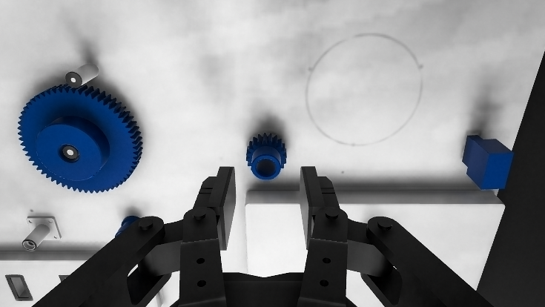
the small blue gear at (263, 148) depth from viewpoint - 7.6 inches.
farther item, point (165, 250) vs the blue peg at (494, 166) - The blue peg at (494, 166).
measured distance the small blue gear at (263, 148) to the blue peg at (494, 166) - 4.6 inches.
point (106, 162) distance to camera - 7.9 inches.
estimated depth of point (121, 265) - 4.5 inches.
Distance (point (106, 162), point (121, 265)) - 4.1 inches.
